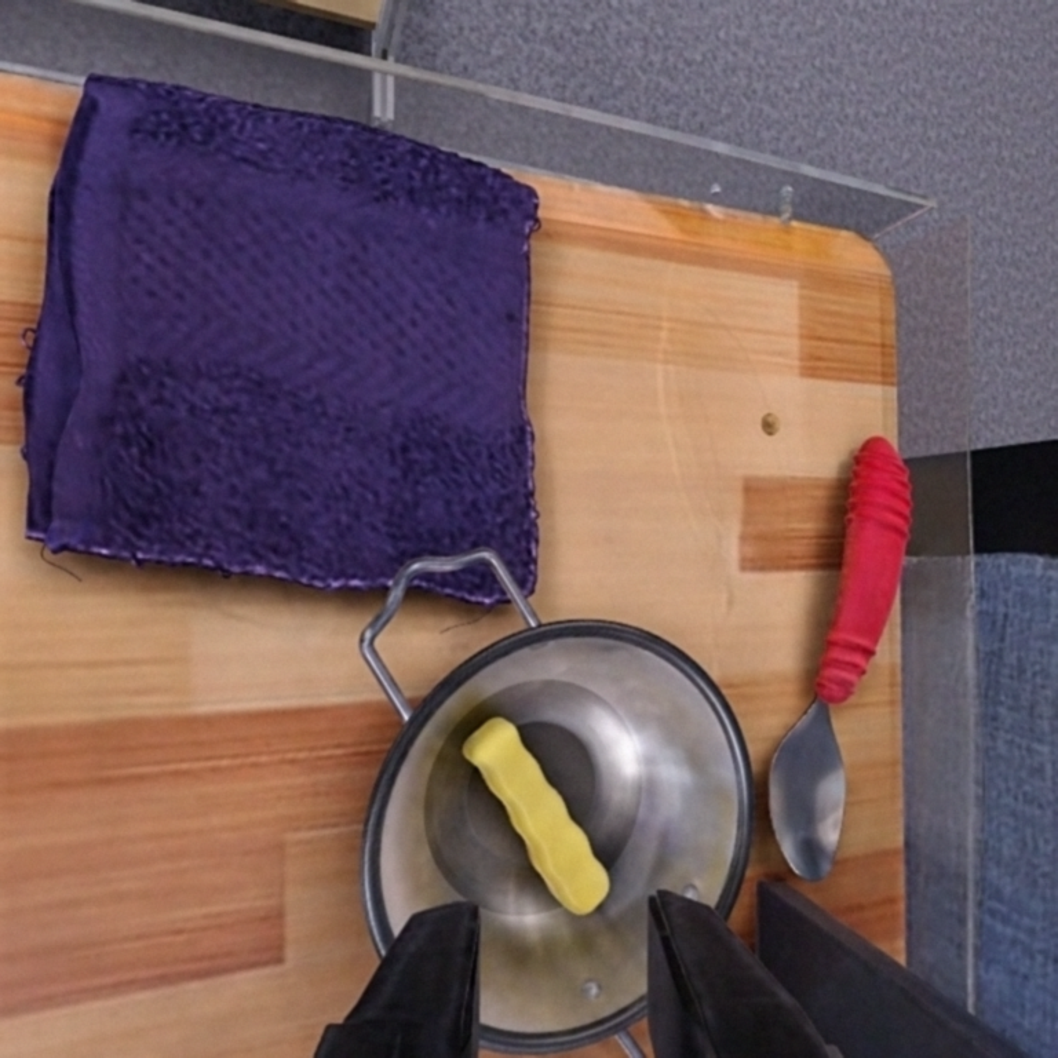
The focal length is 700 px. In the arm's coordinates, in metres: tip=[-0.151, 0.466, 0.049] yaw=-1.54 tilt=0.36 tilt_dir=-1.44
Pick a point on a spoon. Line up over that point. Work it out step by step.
Spoon: at (876, 551)
Spot straight below the gripper: (469, 820)
Error right in the picture ≈ 0.123 m
Error up in the picture ≈ 0.069 m
Picture right, in the arm's axes = (cos(yaw), sin(yaw)) = (cos(-1.54), sin(-1.54)) = (0.031, -1.000)
Picture up, in the arm's axes = (-sin(yaw), cos(yaw)) = (1.000, 0.031)
Move = error right · picture right + error up · picture up = 0.123 · (0.031, -1.000) + 0.069 · (1.000, 0.031) = (0.073, -0.121) m
Goal = tip + move = (-0.151, 0.466) + (0.073, -0.121) = (-0.078, 0.345) m
Length of the move = √(0.073² + (-0.121)²) = 0.141 m
Lined up before moving (within 0.02 m)? 0.141 ≥ 0.02, so no
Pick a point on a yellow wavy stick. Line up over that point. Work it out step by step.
Yellow wavy stick: at (543, 836)
Spot straight below the gripper: (469, 820)
Error right in the picture ≈ 0.015 m
Error up in the picture ≈ 0.000 m
Picture right, in the arm's axes = (cos(yaw), sin(yaw)) = (cos(-1.54), sin(-1.54)) = (0.031, -1.000)
Picture up, in the arm's axes = (-sin(yaw), cos(yaw)) = (1.000, 0.031)
Move = error right · picture right + error up · picture up = 0.015 · (0.031, -1.000) + 0.000 · (1.000, 0.031) = (0.000, -0.015) m
Goal = tip + move = (-0.151, 0.466) + (0.000, -0.015) = (-0.151, 0.451) m
Length of the move = √(0.000² + (-0.015)²) = 0.015 m
Lined up before moving (within 0.02 m)? 0.015 < 0.02, so yes
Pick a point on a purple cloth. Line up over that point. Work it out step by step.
Purple cloth: at (385, 423)
Spot straight below the gripper: (469, 820)
Error right in the picture ≈ -0.023 m
Error up in the picture ≈ 0.100 m
Picture right, in the arm's axes = (cos(yaw), sin(yaw)) = (cos(-1.54), sin(-1.54)) = (0.031, -1.000)
Picture up, in the arm's axes = (-sin(yaw), cos(yaw)) = (1.000, 0.031)
Move = error right · picture right + error up · picture up = -0.023 · (0.031, -1.000) + 0.100 · (1.000, 0.031) = (0.099, 0.026) m
Goal = tip + move = (-0.151, 0.466) + (0.099, 0.026) = (-0.052, 0.492) m
Length of the move = √(0.099² + 0.026²) = 0.102 m
Lined up before moving (within 0.02 m)? 0.102 ≥ 0.02, so no
